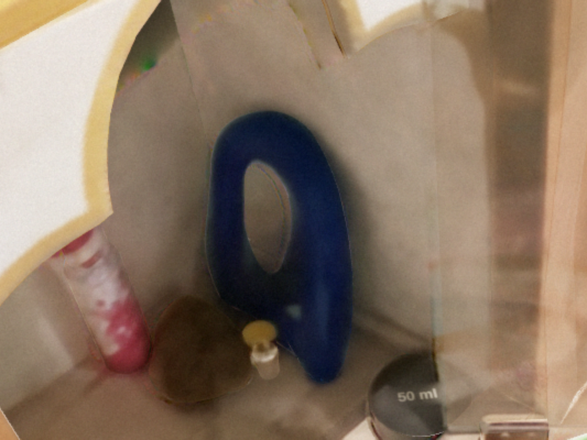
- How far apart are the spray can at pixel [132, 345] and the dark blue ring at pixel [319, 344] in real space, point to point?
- 14.8 centimeters
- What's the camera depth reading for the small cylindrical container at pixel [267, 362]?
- 71.3 centimeters
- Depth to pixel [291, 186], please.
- 67.1 centimeters
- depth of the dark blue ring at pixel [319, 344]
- 71.5 centimeters
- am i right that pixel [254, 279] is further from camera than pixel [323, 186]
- yes
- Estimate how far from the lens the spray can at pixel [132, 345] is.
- 73.4 centimeters
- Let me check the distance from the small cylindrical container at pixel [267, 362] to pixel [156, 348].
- 8.4 centimeters
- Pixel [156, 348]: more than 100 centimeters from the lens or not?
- no
